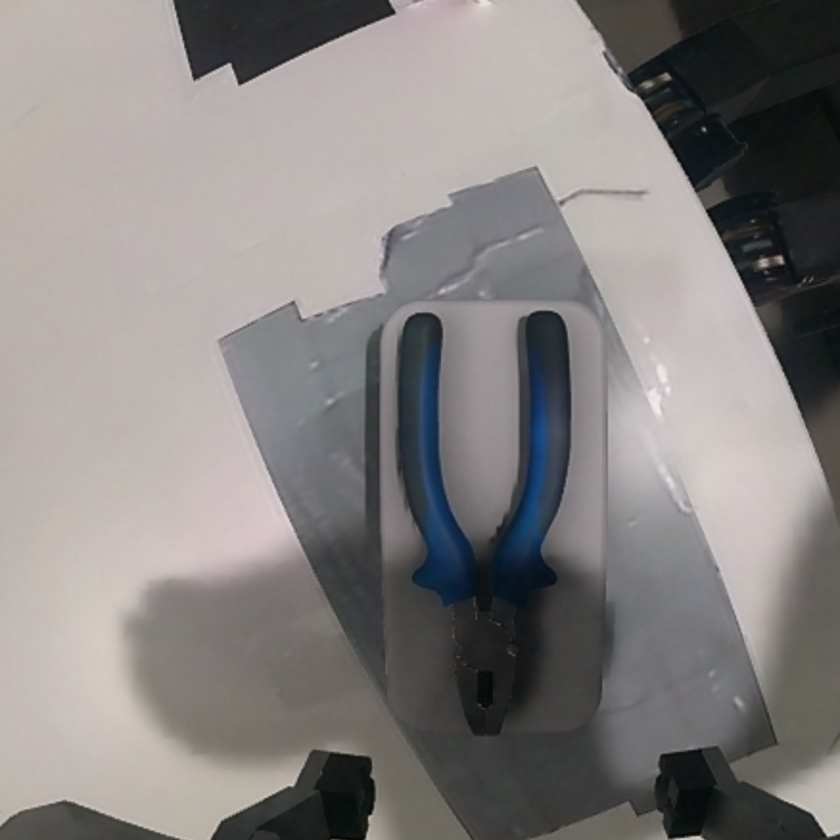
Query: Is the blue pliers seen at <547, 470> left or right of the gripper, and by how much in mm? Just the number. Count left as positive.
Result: -11
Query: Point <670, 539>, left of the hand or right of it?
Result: right
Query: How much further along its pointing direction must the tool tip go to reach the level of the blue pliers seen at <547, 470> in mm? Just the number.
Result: 63
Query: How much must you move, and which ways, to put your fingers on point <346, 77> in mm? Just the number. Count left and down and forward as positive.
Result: (+84, -247, +158)
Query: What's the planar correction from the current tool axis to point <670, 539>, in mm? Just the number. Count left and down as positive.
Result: (-74, -19)
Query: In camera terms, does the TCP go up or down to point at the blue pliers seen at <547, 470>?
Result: up
